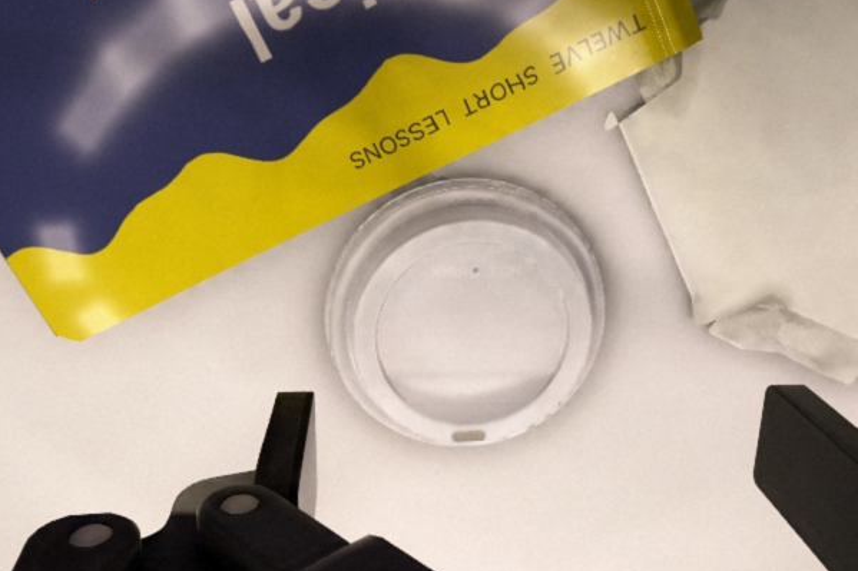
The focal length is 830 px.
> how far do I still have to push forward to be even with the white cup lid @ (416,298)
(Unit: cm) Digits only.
8.4
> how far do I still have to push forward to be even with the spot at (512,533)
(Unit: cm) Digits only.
10.4
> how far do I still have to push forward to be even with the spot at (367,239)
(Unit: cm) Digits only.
9.3
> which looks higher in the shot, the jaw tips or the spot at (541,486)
The jaw tips
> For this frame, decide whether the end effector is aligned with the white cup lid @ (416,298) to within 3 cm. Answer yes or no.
Yes
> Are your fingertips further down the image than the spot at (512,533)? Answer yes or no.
No
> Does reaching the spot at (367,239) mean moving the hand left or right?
left
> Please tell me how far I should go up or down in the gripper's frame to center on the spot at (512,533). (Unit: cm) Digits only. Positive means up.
-10.1
